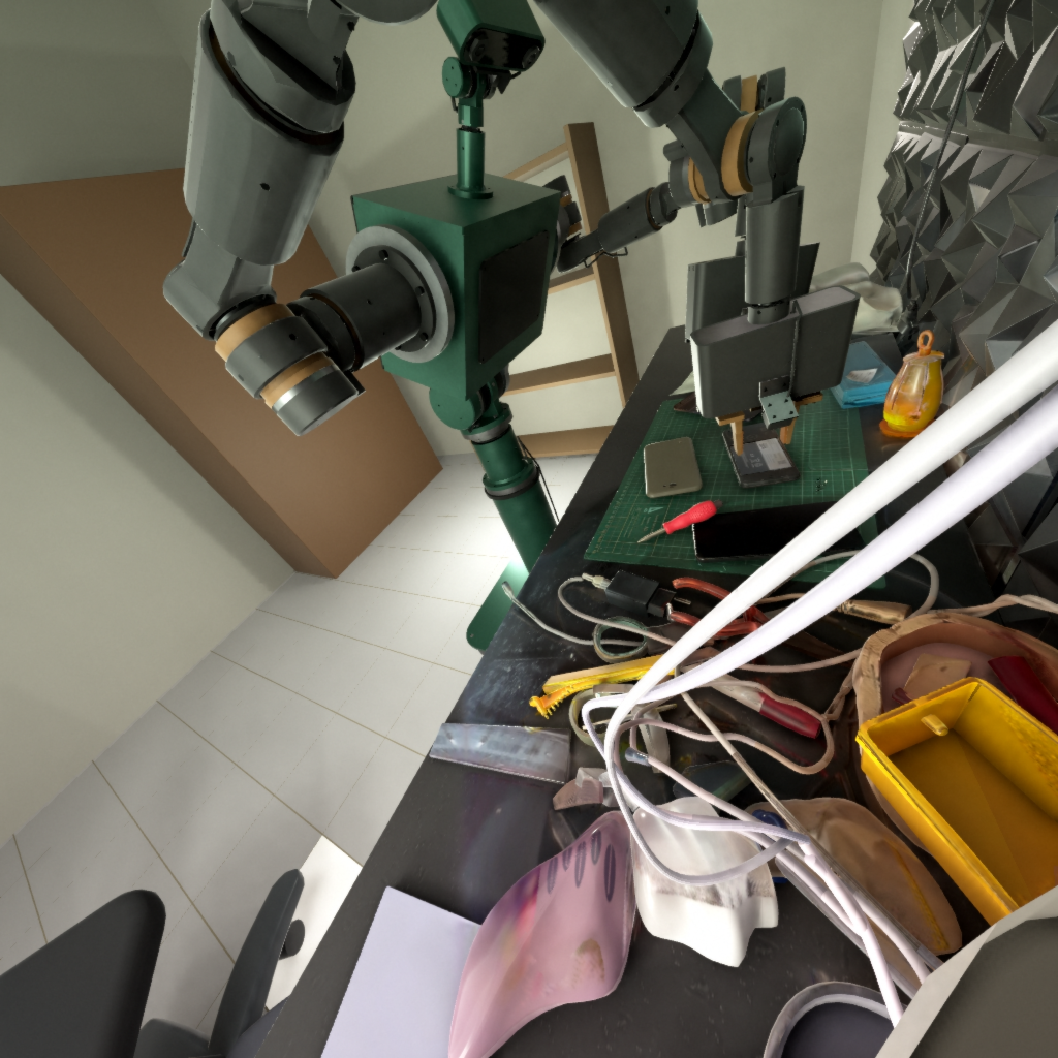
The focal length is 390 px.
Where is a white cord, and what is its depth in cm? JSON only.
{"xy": [987, 466], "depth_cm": 2.5}
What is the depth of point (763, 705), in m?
0.30
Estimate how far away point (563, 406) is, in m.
2.35
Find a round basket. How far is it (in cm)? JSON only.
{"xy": [868, 673], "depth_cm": 26.3}
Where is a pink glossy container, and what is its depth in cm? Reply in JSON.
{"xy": [589, 914], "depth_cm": 21.4}
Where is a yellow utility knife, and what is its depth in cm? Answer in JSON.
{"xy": [560, 686], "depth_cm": 37.1}
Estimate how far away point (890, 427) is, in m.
0.50
